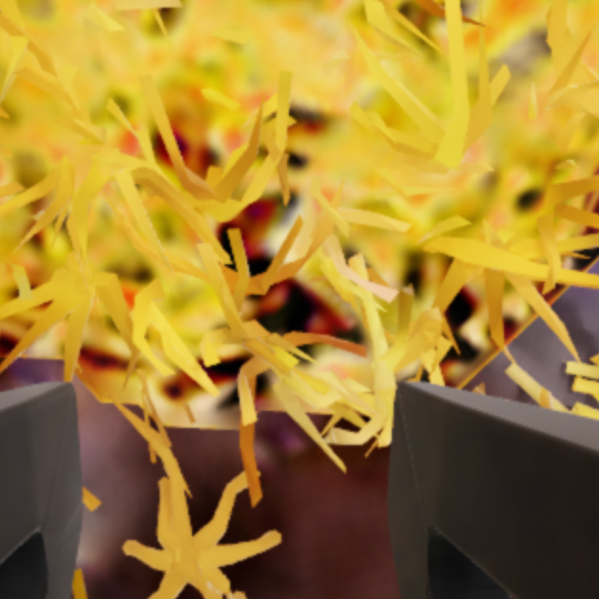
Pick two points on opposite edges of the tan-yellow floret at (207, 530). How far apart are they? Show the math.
Physical span: about 1.6 cm
Opposite edges: (174, 598), (233, 479)
Span in pixels = sqrt((233 - 174)^2 + (598 - 479)^2) = 133 px
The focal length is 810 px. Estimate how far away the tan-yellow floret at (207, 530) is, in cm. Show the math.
Depth = focal length * physical span / span in pixels = 810 * 1.6 / 133 = 9.7 cm
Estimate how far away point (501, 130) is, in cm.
9.6
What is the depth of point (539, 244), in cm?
10.0
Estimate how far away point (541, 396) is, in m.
0.104
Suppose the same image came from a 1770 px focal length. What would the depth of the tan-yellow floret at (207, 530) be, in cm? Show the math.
Depth = focal length * physical span / span in pixels = 1770 * 1.6 / 133 = 21.3 cm
